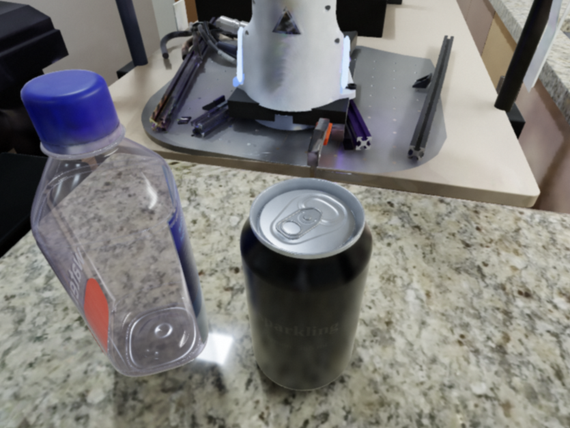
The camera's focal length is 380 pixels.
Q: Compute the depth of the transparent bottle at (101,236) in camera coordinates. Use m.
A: ~0.166 m
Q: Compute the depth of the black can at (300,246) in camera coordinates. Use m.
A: ~0.169 m
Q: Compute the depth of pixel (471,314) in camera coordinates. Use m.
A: ~0.279 m
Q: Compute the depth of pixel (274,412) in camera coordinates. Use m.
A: ~0.233 m
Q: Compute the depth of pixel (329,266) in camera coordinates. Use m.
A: ~0.166 m
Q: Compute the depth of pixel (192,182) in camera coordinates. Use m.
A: ~0.403 m
